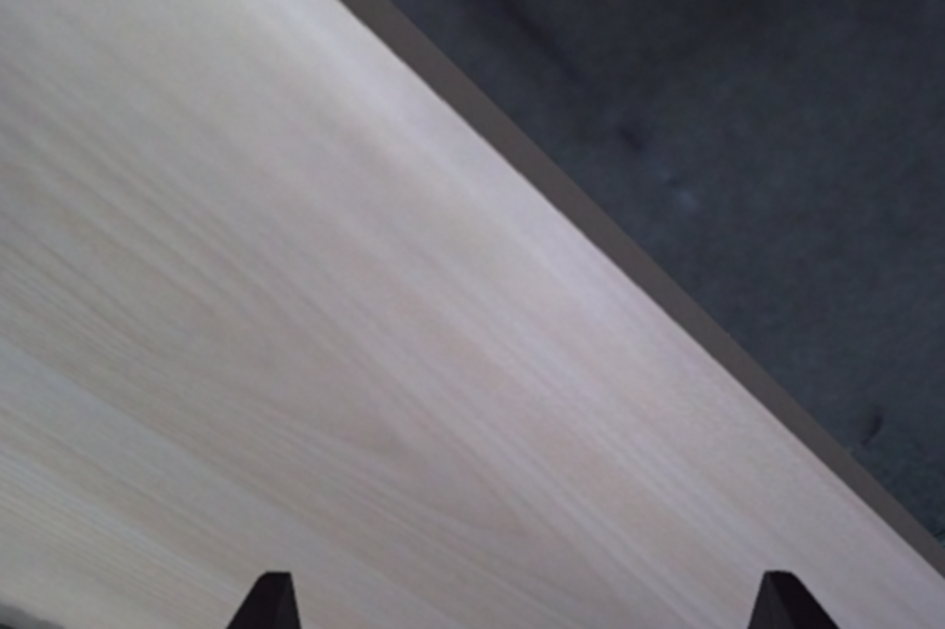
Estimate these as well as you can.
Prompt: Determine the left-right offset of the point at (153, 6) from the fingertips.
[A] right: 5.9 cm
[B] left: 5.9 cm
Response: [B]

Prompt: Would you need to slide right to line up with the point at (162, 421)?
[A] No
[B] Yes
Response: [A]

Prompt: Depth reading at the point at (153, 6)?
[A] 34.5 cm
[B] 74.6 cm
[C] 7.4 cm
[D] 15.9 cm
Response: [D]

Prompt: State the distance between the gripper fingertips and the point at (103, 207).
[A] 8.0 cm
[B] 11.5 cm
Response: [B]

